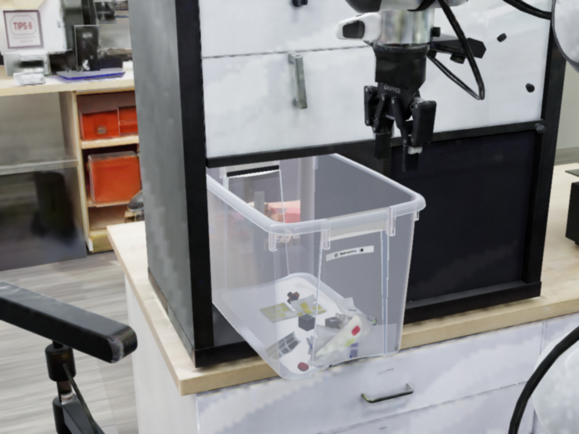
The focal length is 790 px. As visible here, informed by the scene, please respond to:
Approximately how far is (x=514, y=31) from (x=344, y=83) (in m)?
0.351

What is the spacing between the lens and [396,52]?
103.7 centimetres

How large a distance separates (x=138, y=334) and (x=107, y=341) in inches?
54.03

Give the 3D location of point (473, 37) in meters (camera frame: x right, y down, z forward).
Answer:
(0.332, -0.325, 1.423)

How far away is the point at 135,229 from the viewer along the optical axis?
211.4 centimetres

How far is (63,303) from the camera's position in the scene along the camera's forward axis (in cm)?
78.7

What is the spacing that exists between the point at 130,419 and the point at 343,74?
5.955 feet

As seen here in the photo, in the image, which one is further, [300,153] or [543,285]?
[543,285]

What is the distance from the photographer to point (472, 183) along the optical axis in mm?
1547

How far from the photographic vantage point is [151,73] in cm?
144.3

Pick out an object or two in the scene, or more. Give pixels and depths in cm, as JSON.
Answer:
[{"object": "sheet", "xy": [352, 329], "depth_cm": 134.3}]

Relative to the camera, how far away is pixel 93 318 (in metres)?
0.758

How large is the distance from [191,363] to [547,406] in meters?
0.893

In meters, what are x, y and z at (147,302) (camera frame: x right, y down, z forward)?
(-0.307, 0.183, 1.701)

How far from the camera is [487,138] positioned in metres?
1.527

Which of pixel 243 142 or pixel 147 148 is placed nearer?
pixel 243 142

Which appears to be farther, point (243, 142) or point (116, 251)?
point (116, 251)

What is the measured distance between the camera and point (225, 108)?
4.244 ft
